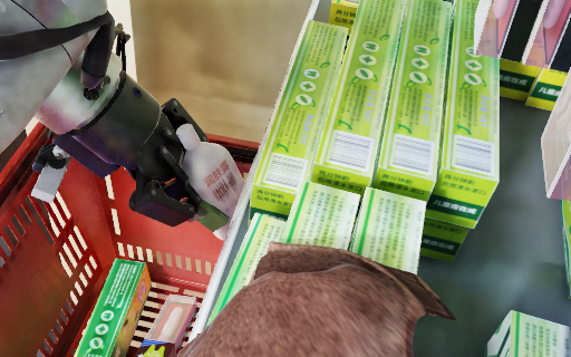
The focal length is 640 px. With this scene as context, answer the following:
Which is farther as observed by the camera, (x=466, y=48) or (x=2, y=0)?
(x=466, y=48)

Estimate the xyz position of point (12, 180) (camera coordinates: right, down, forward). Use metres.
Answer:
(-0.295, 0.002, 0.697)

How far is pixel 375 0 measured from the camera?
0.468 meters

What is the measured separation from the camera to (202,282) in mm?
889

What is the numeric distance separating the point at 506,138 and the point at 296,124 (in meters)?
0.188

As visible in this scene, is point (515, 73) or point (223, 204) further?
point (223, 204)

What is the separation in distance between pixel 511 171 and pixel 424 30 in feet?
0.430

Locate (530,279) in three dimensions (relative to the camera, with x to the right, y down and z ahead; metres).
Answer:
(0.162, 0.067, 0.426)

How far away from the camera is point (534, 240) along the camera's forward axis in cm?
44.9

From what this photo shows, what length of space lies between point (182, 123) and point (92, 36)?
211mm

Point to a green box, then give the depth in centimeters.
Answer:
(108, 324), 78.9 centimeters

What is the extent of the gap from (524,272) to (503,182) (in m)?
0.081

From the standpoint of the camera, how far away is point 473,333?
395 millimetres

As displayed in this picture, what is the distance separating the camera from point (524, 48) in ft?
1.079

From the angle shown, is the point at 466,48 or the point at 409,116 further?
the point at 466,48

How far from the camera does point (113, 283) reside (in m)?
0.828

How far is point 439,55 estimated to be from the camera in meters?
0.432

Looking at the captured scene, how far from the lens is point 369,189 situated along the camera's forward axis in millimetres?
344
